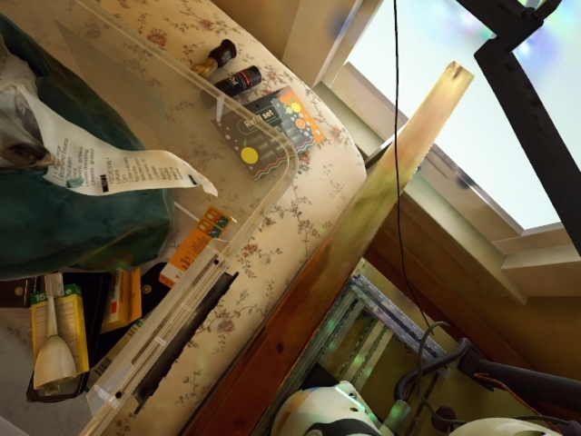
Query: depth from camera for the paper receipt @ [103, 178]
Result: 30.3 cm
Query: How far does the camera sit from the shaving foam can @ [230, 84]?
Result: 54.7 cm
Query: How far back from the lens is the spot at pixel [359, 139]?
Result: 101.0 cm
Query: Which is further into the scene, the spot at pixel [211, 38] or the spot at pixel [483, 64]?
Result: the spot at pixel [211, 38]
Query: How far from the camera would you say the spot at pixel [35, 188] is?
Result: 25.0 cm
